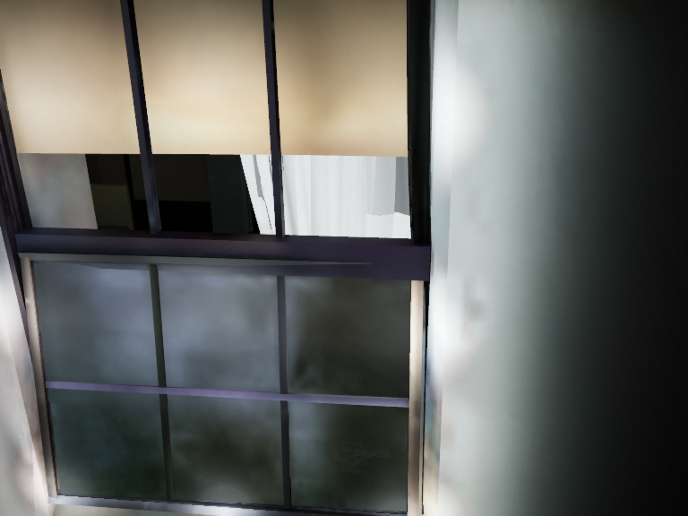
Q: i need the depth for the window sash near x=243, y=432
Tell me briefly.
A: The depth is 7.9 ft.
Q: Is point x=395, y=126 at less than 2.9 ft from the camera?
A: No.
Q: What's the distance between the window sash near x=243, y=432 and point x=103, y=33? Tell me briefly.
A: They're about 4.0 ft apart.
